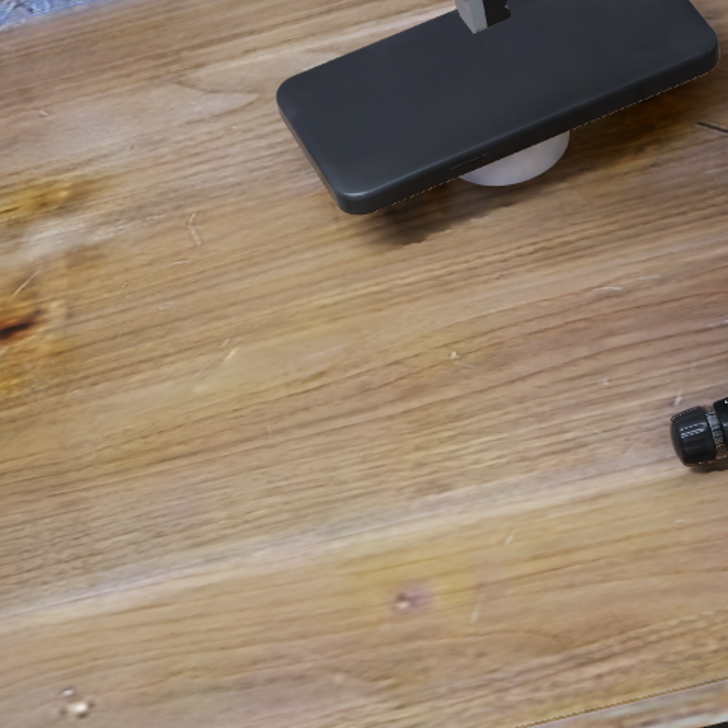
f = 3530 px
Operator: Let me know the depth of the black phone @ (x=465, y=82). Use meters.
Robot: 1.42 m
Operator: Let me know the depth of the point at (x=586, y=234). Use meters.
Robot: 1.40 m
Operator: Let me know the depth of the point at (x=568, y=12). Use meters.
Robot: 1.44 m
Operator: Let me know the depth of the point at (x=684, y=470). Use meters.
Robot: 1.30 m
